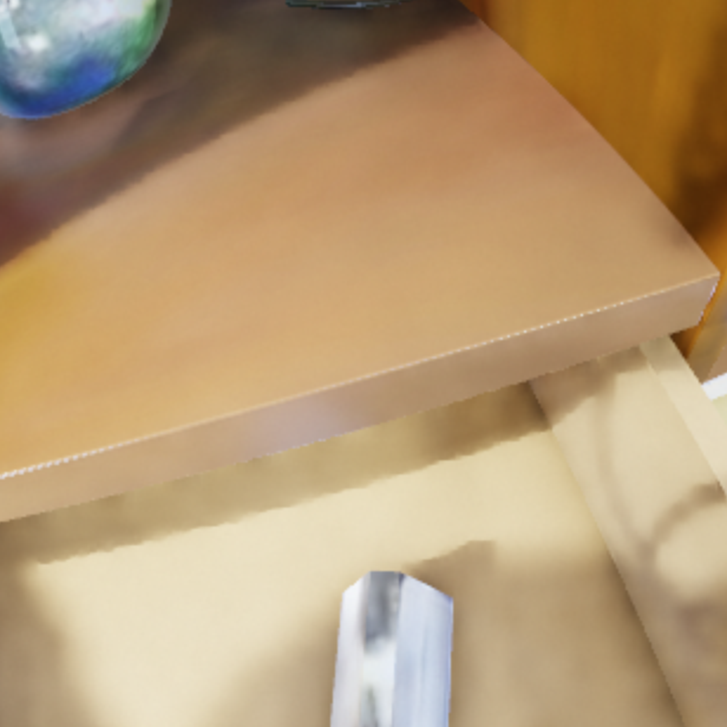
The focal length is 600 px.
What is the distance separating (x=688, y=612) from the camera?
0.144m

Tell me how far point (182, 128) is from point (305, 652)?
0.177m

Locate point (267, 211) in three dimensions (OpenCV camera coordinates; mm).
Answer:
(-24, -37, 143)

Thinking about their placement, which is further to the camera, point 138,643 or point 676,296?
point 138,643

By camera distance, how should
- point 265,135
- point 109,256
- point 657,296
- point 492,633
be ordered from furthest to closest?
point 492,633, point 265,135, point 109,256, point 657,296

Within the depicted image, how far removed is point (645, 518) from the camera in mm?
161

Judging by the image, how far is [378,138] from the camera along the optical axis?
15.7cm

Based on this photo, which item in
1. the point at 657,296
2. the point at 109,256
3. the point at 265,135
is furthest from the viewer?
the point at 265,135

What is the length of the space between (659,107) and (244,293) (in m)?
0.105

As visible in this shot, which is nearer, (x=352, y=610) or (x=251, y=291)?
(x=251, y=291)

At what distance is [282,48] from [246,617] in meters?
0.206

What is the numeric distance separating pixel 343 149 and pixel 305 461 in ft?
0.407

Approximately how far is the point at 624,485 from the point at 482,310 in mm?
92

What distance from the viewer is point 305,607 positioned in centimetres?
19.8

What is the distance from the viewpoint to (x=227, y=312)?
126 millimetres

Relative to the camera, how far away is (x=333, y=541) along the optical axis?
0.694ft

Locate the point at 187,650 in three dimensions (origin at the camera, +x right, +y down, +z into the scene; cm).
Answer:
(-6.3, 10.2, 19.2)

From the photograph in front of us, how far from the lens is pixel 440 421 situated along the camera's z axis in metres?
0.236

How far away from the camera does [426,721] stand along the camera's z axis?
15.6 centimetres

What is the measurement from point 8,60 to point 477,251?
0.161 meters

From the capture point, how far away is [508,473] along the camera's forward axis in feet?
0.718

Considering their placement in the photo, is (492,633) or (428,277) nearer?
(428,277)

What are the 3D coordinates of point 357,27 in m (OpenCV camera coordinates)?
(-0.003, -0.128, 0.204)
